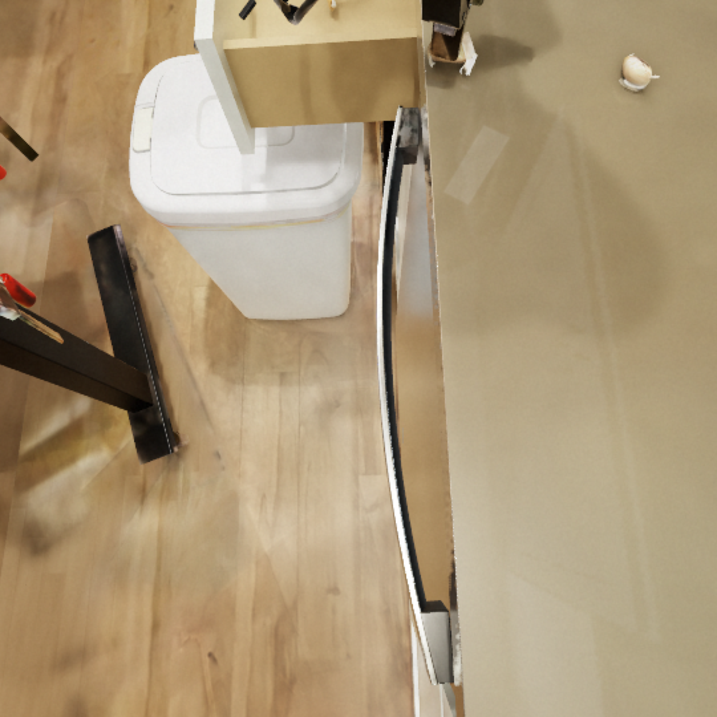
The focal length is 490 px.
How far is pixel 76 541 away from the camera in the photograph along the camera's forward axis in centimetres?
120.5

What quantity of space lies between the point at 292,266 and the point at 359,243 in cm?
43.3

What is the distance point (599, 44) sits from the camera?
42.7 cm

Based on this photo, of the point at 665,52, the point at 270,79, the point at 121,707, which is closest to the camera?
the point at 665,52

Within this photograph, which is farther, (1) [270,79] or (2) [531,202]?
(1) [270,79]

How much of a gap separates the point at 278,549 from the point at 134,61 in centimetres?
158.9

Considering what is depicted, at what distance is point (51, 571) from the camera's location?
118.6cm

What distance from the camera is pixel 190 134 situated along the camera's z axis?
32.54 inches

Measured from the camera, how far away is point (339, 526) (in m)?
1.19

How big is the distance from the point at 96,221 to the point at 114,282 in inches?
11.35

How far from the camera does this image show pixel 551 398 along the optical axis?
34.3 cm

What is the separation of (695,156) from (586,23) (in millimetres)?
150

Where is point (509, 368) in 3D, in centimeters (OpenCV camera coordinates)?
(10.7, 0.8, 35.0)

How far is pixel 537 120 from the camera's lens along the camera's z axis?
408 mm

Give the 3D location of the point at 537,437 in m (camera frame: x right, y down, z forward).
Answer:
(0.123, 0.055, 0.335)

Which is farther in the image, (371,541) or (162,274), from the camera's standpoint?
(162,274)

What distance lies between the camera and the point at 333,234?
0.92m
